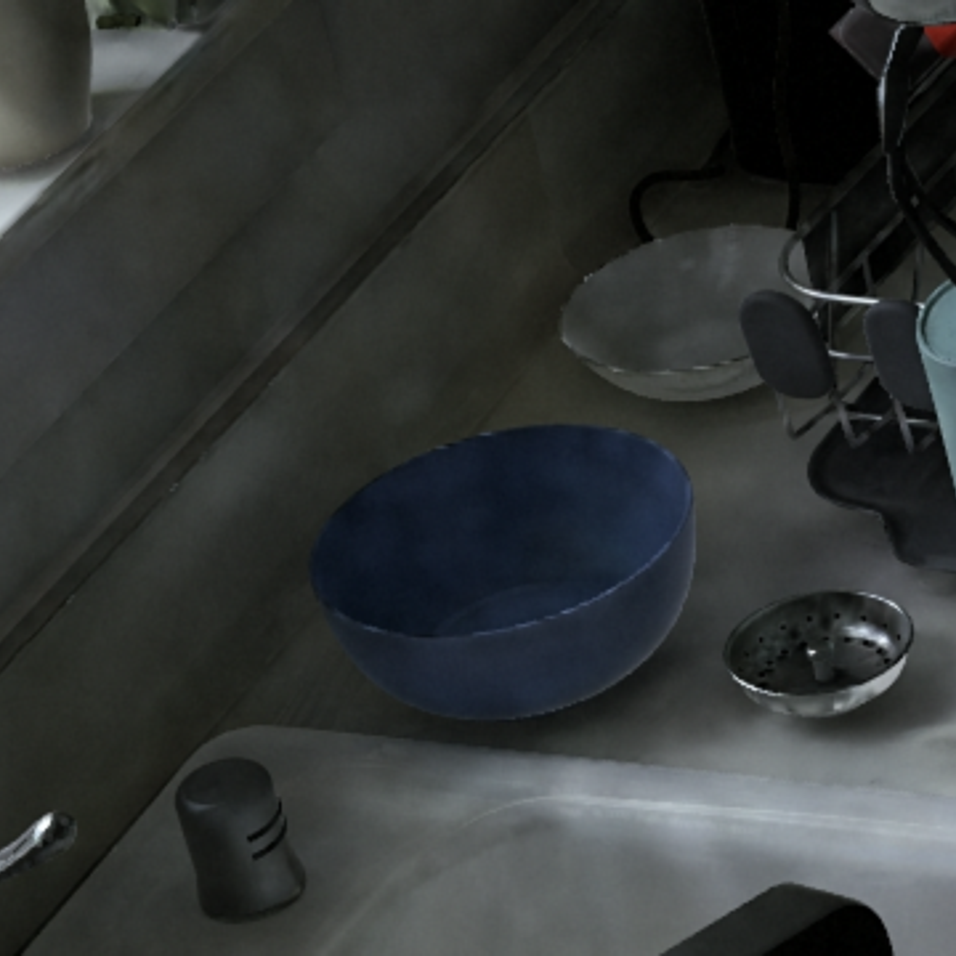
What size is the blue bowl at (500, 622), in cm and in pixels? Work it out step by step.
True span ≈ 16.1 cm
Opposite edges: (334, 634), (695, 514)
Span in the image = √((695 − 334)² + (634 − 514)²) = 380 px
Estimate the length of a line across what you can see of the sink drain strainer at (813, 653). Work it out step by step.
True span ≈ 7.7 cm
Opposite edges: (722, 653), (904, 653)
Span in the image = 904 − 722 = 182 px
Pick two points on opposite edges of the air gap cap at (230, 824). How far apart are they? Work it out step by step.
True span ≈ 6.7 cm
Opposite edges: (210, 762), (262, 918)
Span in the image = √((262 − 210)² + (918 − 762)²) = 164 px
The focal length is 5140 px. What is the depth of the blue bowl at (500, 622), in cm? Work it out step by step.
Depth = focal length × true span / span in the image = 5140 × 16.1 / 380 = 217.8 cm
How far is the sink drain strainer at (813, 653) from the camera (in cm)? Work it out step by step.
Depth = focal length × true span / span in the image = 5140 × 7.7 / 182 = 217.5 cm
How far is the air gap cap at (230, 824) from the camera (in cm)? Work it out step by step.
Depth = focal length × true span / span in the image = 5140 × 6.7 / 164 = 210.0 cm
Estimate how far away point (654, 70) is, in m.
2.60
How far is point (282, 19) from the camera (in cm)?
229.7
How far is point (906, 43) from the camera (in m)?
1.93
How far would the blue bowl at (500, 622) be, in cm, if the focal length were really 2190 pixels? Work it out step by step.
Depth = focal length × true span / span in the image = 2190 × 16.1 / 380 = 92.8 cm
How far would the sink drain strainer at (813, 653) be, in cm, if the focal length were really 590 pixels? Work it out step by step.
Depth = focal length × true span / span in the image = 590 × 7.7 / 182 = 25.0 cm
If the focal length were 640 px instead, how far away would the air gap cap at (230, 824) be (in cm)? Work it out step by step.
Depth = focal length × true span / span in the image = 640 × 6.7 / 164 = 26.1 cm
